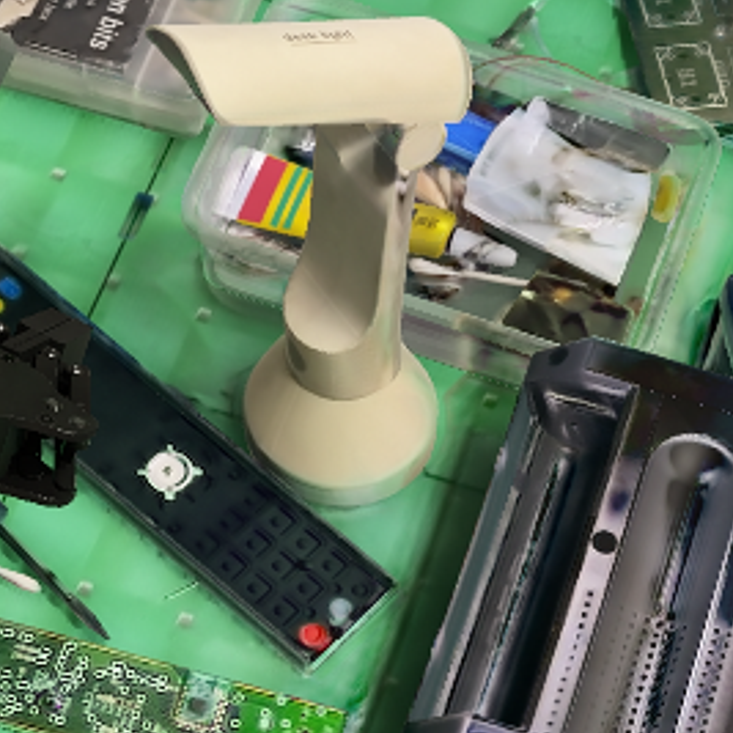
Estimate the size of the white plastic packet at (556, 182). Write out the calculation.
Real size: about 6.4 cm
Edge pixels: (486, 143), (639, 230)
Size in pixels = sqrt((639 - 486)^2 + (230 - 143)^2) = 176 px
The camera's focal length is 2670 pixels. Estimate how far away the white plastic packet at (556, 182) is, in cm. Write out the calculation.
Distance from the camera = focal length * real size / size in pixels = 2670 * 6.4 / 176 = 97.1 cm
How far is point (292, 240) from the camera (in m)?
0.978
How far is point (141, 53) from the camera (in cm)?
99.4
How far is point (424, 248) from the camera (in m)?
0.958
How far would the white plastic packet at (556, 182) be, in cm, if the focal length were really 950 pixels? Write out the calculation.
Distance from the camera = focal length * real size / size in pixels = 950 * 6.4 / 176 = 34.5 cm
